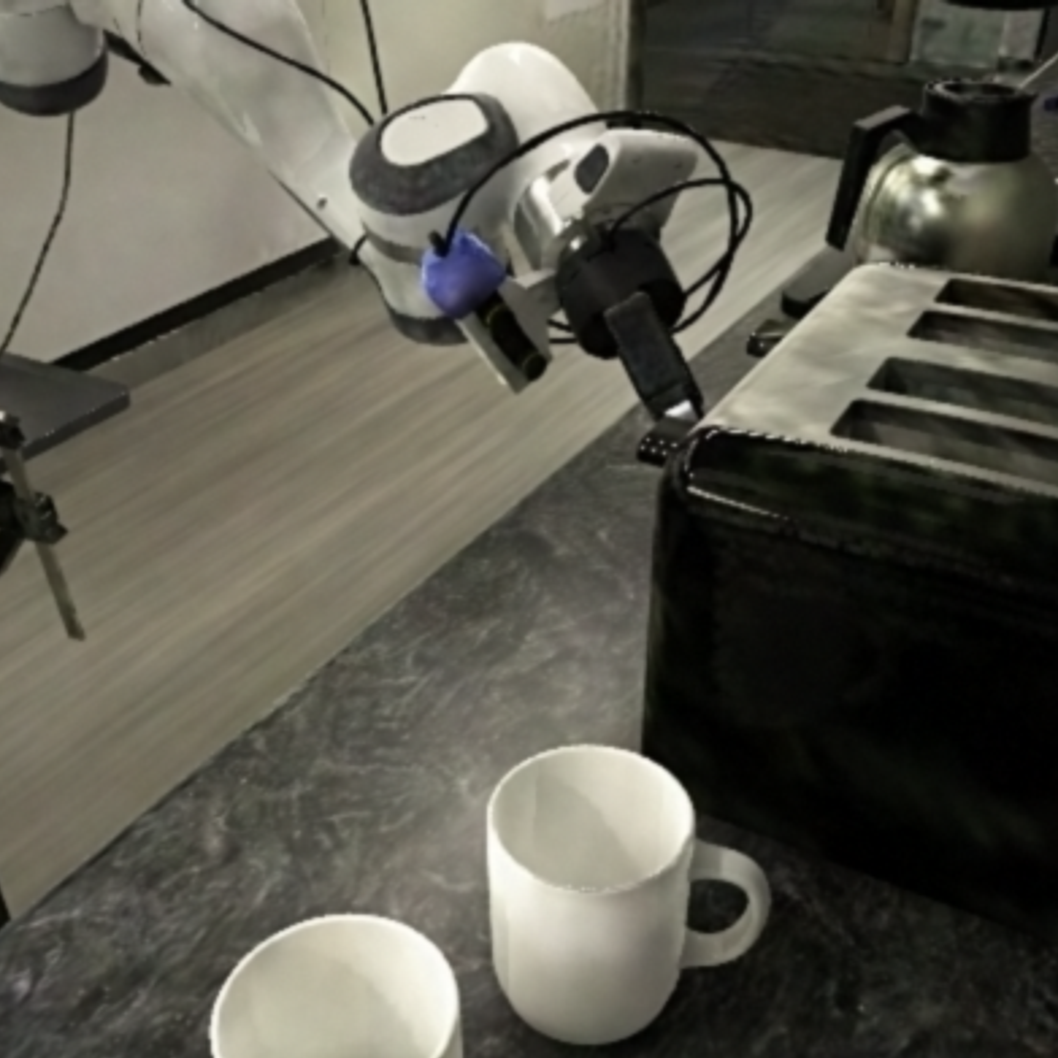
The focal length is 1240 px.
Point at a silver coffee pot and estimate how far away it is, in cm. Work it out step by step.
Position in the image: (972, 185)
Edges: (841, 170), (1057, 182)
Apparent size = √((1057 - 841)² + (182 - 170)²) = 216 px
True size ≈ 18.1 cm
Distance = focal length × true size / apparent size = 1240 × 18.1 / 216 = 103.9 cm
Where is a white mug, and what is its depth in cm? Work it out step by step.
Position in the image: (588, 921)
Edges: (511, 770), (673, 987)
Apparent size = √((673 - 511)² + (987 - 770)²) = 271 px
True size ≈ 10.4 cm
Distance = focal length × true size / apparent size = 1240 × 10.4 / 271 = 47.6 cm
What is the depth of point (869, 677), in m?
0.498
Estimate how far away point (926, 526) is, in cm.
46.4
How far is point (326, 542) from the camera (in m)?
2.437
